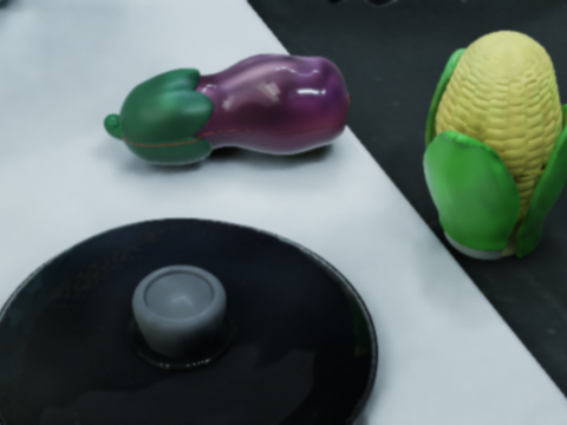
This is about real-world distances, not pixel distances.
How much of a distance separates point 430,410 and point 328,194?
0.100m

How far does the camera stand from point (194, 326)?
1.517 ft

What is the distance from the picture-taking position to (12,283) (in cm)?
51.4

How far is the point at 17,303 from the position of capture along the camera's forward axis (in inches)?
19.45

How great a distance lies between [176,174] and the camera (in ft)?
1.820

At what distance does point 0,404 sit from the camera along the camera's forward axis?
466mm

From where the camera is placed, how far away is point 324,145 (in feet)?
1.854

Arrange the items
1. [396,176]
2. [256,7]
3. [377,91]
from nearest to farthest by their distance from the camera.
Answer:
[396,176], [377,91], [256,7]

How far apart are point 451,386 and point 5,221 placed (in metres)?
0.160

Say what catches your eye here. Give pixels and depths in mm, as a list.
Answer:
- purple eggplant (274, 111): 537 mm
- green leaf (455, 177): 497 mm

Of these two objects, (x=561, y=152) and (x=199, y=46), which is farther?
(x=199, y=46)

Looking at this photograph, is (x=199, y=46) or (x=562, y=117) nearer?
(x=562, y=117)

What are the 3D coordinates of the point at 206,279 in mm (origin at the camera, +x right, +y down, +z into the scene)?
(-23, 19, 476)

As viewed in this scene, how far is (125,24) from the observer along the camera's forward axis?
0.622m

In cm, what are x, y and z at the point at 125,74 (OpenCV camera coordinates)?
(-5.8, -5.1, 59.8)

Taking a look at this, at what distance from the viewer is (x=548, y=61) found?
49.2cm

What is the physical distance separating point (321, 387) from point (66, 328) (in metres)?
0.078

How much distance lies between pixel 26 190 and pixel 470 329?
0.159 meters
